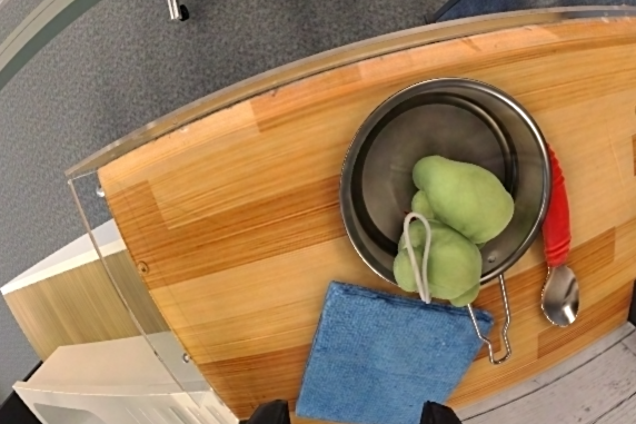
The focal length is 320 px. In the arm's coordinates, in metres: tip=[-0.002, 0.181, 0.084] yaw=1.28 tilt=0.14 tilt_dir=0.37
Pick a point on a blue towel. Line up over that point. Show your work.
Blue towel: pixel (356, 336)
Spot straight below the gripper: (346, 330)
Gap right in the picture ≈ 0.006 m
Gap up in the picture ≈ -0.005 m
Picture right, in the arm's axes = (cos(yaw), sin(yaw)) = (cos(1.28), sin(1.28)) = (0.287, 0.958)
Picture up, in the arm's axes = (-sin(yaw), cos(yaw)) = (-0.958, 0.287)
Move = gap right × picture right + gap up × picture up = 0.006 × (0.287, 0.958) + (-0.005) × (-0.958, 0.287) = (0.007, 0.004) m
New position = tip + move = (-0.002, 0.181) + (0.007, 0.004) = (0.005, 0.185) m
Distance to move = √(0.007² + 0.004²) = 0.008 m
Already lined up (within 0.02 m)? 0.008 < 0.02, so yes
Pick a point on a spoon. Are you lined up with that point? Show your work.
Spoon: pixel (560, 288)
Spot straight below the gripper: (346, 330)
Gap right in the picture ≈ 0.144 m
Gap up in the picture ≈ 0.006 m
Picture right, in the arm's axes = (cos(yaw), sin(yaw)) = (cos(1.28), sin(1.28)) = (0.287, 0.958)
Picture up, in the arm's axes = (-sin(yaw), cos(yaw)) = (-0.958, 0.287)
Move = gap right × picture right + gap up × picture up = 0.144 × (0.287, 0.958) + 0.006 × (-0.958, 0.287) = (0.036, 0.140) m
New position = tip + move = (-0.002, 0.181) + (0.036, 0.140) = (0.034, 0.321) m
Distance to move = √(0.036² + 0.140²) = 0.145 m
Lined up (within 0.02 m)? 0.145 ≥ 0.02, so no
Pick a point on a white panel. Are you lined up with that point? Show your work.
White panel: pixel (60, 265)
Spot straight below the gripper: (346, 330)
Gap right in the picture ≈ -0.357 m
Gap up in the picture ≈ -0.036 m (measured in the arm's xy plane; from this camera angle, the point appears above the landing spot)
Picture right, in the arm's axes = (cos(yaw), sin(yaw)) = (cos(1.28), sin(1.28)) = (0.287, 0.958)
Picture up, in the arm's axes = (-sin(yaw), cos(yaw)) = (-0.958, 0.287)
Move = gap right × picture right + gap up × picture up = -0.357 × (0.287, 0.958) + (-0.036) × (-0.958, 0.287) = (-0.068, -0.352) m
New position = tip + move = (-0.002, 0.181) + (-0.068, -0.352) = (-0.070, -0.171) m
Distance to move = √((-0.068)² + (-0.352)²) = 0.359 m
Lined up (within 0.02 m)? 0.359 ≥ 0.02, so no
